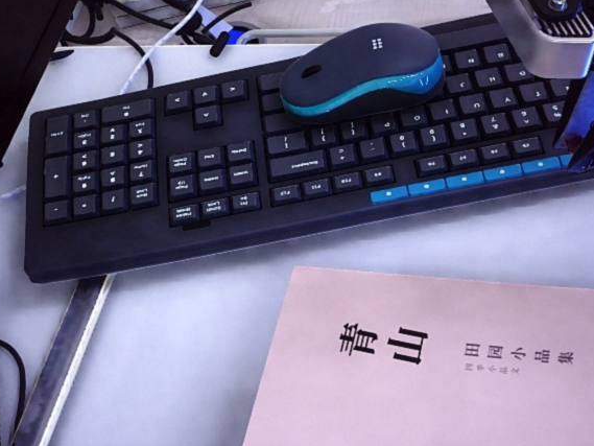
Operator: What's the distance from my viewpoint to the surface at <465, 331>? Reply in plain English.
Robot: Close to 54 centimetres.
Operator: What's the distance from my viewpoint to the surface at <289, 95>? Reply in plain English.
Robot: Close to 71 centimetres.
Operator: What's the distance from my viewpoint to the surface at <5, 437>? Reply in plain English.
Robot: Close to 66 centimetres.
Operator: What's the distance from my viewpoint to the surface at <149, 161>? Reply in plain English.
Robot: Close to 72 centimetres.
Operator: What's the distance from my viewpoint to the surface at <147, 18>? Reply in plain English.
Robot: Close to 90 centimetres.
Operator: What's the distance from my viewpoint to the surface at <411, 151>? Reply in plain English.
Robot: Close to 69 centimetres.
